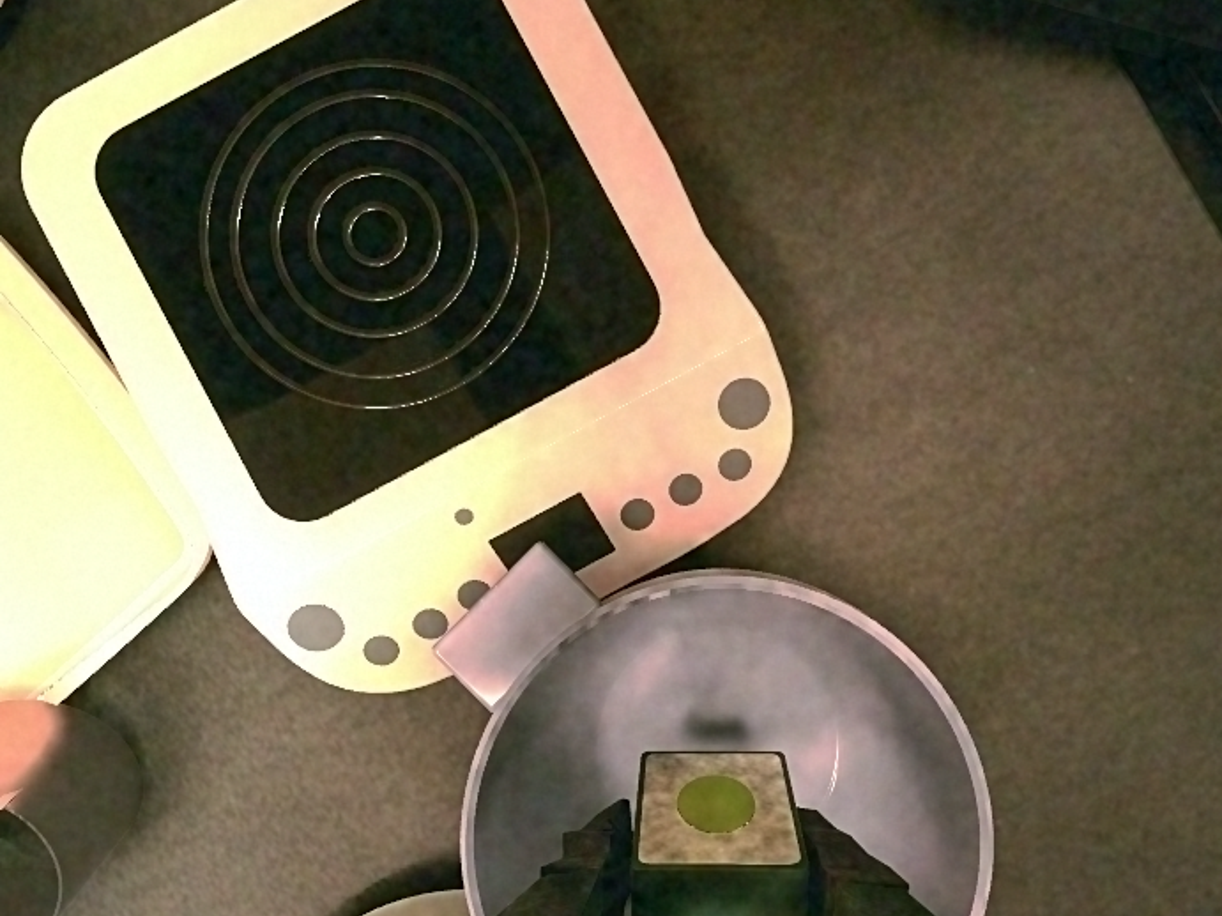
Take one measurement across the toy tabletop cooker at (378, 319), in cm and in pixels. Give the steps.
Physical size ≈ 15.0 cm
Opposite edges: (154, 439), (673, 164)
Apparent size = √((673 - 154)² + (439 - 164)²) = 587 px
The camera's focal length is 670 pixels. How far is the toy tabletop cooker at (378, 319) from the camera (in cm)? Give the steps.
Distance from the camera = focal length × physical size / apparent size = 670 × 15.0 / 587 = 17.1 cm
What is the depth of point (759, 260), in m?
0.20
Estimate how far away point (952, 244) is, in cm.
20.3
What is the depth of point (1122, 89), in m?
0.20
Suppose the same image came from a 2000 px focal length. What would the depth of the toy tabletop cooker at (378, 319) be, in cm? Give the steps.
Distance from the camera = focal length × physical size / apparent size = 2000 × 15.0 / 587 = 51.1 cm
